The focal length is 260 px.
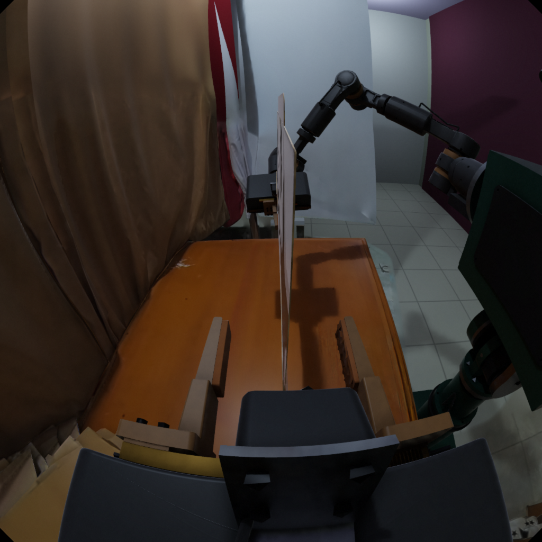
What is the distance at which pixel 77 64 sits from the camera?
0.329 m

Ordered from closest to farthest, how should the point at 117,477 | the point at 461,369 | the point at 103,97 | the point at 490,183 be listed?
the point at 117,477
the point at 490,183
the point at 461,369
the point at 103,97

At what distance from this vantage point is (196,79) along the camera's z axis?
2.621 ft

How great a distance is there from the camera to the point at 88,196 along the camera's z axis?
494mm

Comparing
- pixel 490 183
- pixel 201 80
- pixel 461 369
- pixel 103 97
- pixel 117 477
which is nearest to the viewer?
pixel 117 477

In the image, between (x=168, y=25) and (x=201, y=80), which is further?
(x=201, y=80)

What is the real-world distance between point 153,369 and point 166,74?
0.963 m

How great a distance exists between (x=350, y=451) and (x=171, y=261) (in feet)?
3.371

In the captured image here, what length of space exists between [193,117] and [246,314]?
0.792m

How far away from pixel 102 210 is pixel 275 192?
1.465 ft

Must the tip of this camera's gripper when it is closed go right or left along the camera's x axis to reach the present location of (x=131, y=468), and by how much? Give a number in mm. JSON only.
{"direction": "left", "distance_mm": 45}

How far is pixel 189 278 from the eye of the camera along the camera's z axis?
87.6 cm

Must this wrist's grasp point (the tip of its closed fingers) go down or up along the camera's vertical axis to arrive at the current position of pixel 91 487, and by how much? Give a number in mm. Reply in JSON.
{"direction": "down", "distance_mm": 34}

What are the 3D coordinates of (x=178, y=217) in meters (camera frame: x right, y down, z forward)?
(-0.359, -0.209, 0.942)

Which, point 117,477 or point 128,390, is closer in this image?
point 117,477

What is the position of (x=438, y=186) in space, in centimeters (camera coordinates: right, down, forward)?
(41.9, -21.1, 52.6)

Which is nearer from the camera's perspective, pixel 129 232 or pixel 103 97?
pixel 103 97

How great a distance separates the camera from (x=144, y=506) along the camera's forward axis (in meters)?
0.041

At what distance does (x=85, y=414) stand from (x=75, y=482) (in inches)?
26.14

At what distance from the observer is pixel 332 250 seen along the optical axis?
0.943 m

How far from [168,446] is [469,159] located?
26.32 inches

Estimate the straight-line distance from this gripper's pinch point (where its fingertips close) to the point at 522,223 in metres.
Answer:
0.366

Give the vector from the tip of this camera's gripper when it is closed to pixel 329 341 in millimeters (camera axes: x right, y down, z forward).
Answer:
(142, 149, 500)

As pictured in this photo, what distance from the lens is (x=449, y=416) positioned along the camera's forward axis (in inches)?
2.47

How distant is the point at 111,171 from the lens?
0.559 meters

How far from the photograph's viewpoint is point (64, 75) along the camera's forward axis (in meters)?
0.314

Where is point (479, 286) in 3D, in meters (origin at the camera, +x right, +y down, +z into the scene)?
(0.364, 0.027, 0.345)
